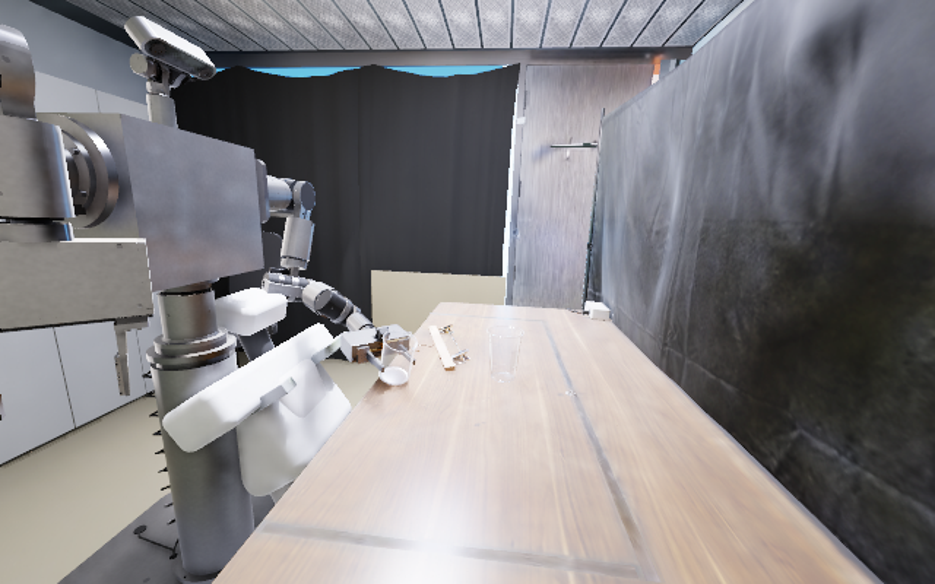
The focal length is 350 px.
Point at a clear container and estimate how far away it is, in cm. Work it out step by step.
Position in the image: (504, 354)
Opposite edges: (505, 325), (505, 382)
Apparent span = 382 - 325 = 57 px
Actual span ≈ 14.2 cm
Distance from the camera = focal length * actual span / apparent span = 350 * 14.2 / 57 = 87.2 cm
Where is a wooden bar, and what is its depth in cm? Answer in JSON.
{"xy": [439, 340], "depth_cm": 111.5}
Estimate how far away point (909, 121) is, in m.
0.428
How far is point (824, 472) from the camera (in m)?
0.510
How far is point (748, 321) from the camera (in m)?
0.671
